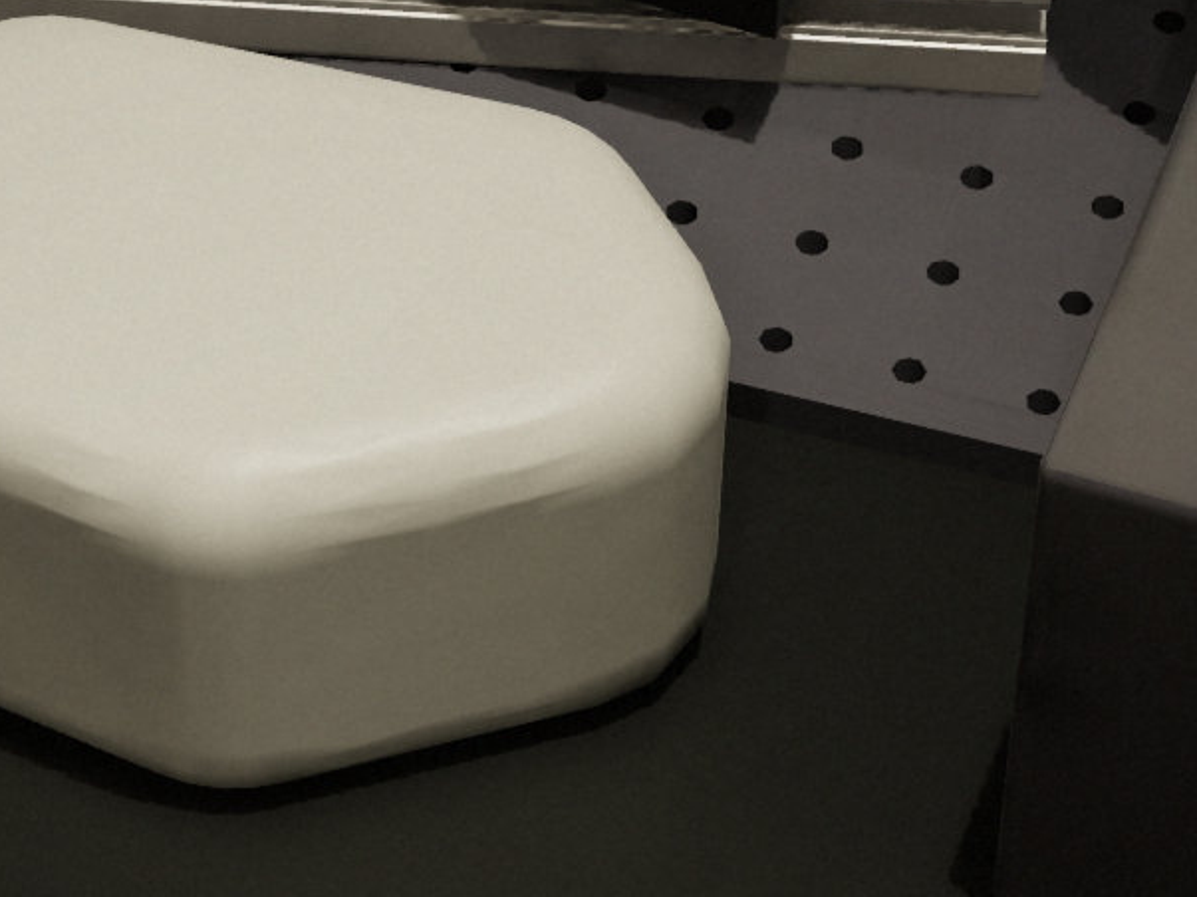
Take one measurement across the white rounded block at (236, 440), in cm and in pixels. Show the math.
Real size ≈ 12.8 cm
Edges: (169, 777), (313, 63)
Size in pixels = √((313 − 169)² + (777 − 63)²) = 728 px
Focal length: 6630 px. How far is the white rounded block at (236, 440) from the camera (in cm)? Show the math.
Distance = focal length × real size ÷ size in pixels = 6630 × 12.8 ÷ 728 = 116.6 cm
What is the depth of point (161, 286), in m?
1.136
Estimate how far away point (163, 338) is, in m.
1.129
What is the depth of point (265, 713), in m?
1.148
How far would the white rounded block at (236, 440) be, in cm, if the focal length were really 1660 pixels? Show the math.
Distance = focal length × real size ÷ size in pixels = 1660 × 12.8 ÷ 728 = 29.2 cm
